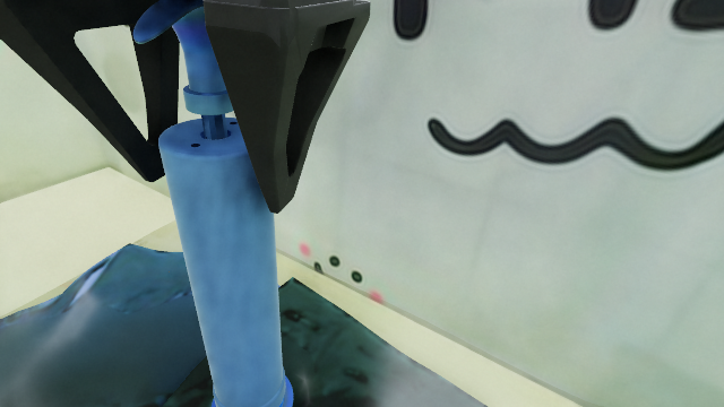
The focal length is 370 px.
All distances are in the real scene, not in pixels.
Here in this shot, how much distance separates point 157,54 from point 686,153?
9.50 inches

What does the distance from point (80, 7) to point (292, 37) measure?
0.084m

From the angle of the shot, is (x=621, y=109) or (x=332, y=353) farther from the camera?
(x=332, y=353)

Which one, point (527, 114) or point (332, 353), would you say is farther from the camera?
point (332, 353)

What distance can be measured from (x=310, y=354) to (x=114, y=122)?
204 millimetres

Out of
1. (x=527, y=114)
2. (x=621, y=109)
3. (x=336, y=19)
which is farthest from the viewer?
(x=527, y=114)

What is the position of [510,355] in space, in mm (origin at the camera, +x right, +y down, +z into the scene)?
(116, 118, 288)

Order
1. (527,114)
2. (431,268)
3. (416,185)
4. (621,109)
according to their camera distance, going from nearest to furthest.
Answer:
(621,109)
(527,114)
(416,185)
(431,268)

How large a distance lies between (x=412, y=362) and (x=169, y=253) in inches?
9.60

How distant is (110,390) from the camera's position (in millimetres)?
244

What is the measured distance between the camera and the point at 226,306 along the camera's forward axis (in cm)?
16.7

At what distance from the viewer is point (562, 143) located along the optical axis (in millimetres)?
201

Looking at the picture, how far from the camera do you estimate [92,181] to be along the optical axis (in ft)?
1.567

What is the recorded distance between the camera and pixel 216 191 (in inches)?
5.31

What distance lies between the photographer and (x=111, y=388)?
0.806ft

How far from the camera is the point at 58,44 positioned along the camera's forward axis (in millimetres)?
111

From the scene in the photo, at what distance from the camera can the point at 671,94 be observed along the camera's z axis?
0.169m

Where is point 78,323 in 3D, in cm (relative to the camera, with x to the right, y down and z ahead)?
(-21.6, 9.2, 28.2)

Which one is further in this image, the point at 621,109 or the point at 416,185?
the point at 416,185

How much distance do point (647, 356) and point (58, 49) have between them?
1.081 feet

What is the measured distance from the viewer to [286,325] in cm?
29.2

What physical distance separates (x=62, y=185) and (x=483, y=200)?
50.6cm

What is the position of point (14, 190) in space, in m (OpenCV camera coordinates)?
(-0.403, -0.015, 0.429)
